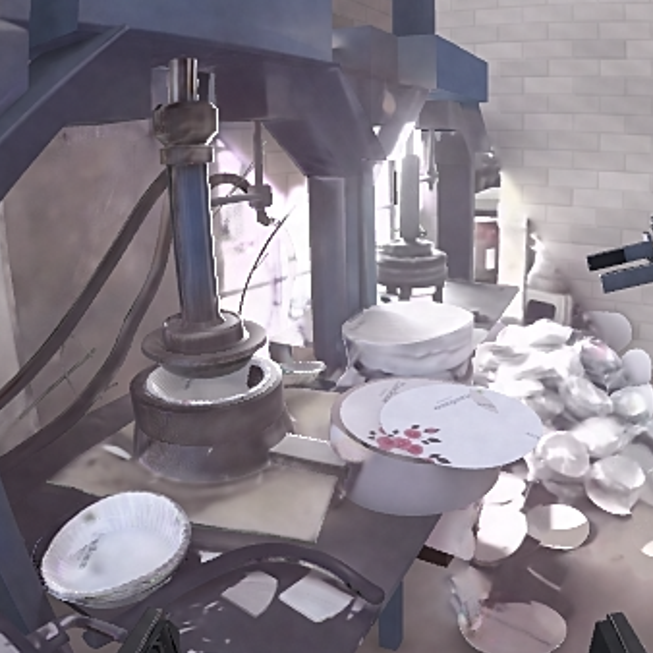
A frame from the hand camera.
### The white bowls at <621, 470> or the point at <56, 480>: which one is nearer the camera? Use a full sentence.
Weighing the white bowls at <621, 470> against the point at <56, 480> for camera distance, the nearer is the point at <56, 480>.

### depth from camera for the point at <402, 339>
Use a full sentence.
From the viewpoint of this photo, the point at <402, 339> is 86.6 centimetres away.

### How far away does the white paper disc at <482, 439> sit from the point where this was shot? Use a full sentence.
Seen from the camera, the white paper disc at <482, 439> lies at a depth of 62.7 centimetres.

